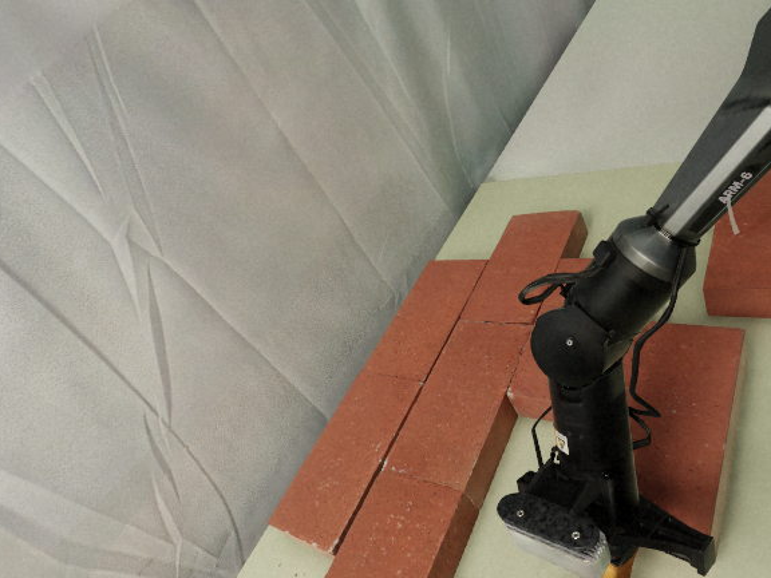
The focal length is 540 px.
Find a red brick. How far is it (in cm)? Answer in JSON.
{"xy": [378, 407], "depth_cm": 72.8}
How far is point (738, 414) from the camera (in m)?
0.548
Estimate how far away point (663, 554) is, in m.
0.499
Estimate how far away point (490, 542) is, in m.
0.580
